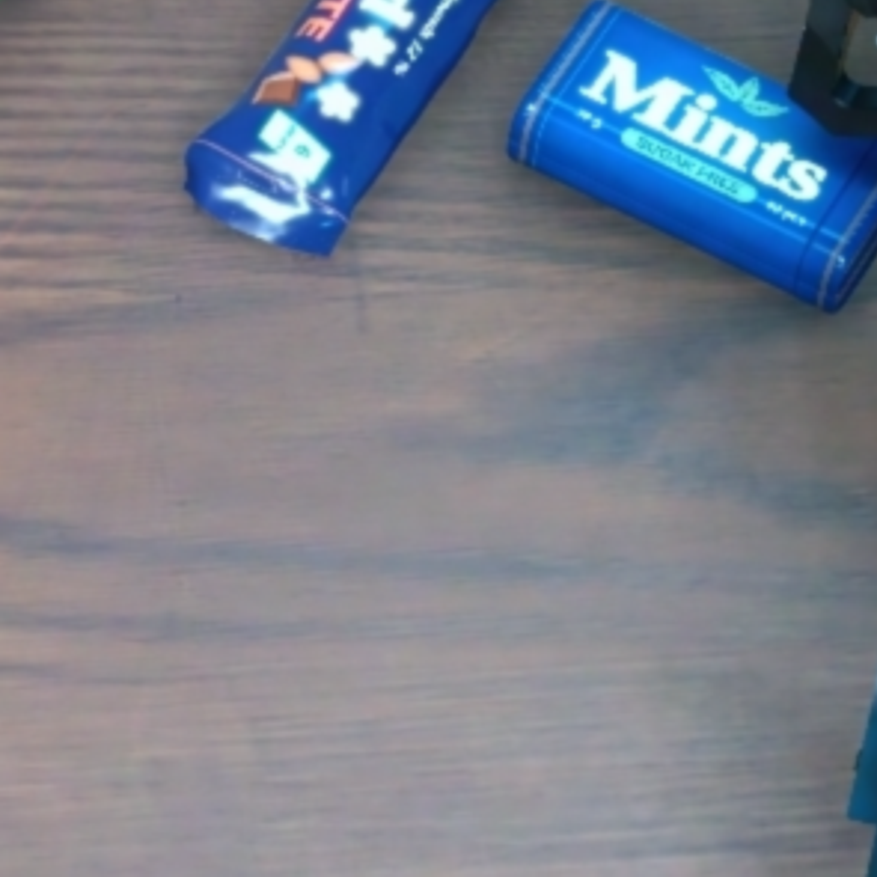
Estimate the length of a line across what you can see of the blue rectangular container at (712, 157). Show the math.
Actual span ≈ 4.1 cm
Edge pixels: (674, 237), (755, 71)
Span in pixels = √((755 - 674)² + (237 - 71)²) = 185 px
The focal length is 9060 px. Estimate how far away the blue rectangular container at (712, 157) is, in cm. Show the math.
Depth = focal length · actual span / span in pixels = 9060 · 4.1 / 185 = 200.8 cm
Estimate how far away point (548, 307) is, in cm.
191.9
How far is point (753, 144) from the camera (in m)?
1.926
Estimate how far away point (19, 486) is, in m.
1.872
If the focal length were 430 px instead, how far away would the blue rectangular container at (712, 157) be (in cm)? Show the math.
Depth = focal length · actual span / span in pixels = 430 · 4.1 / 185 = 9.5 cm
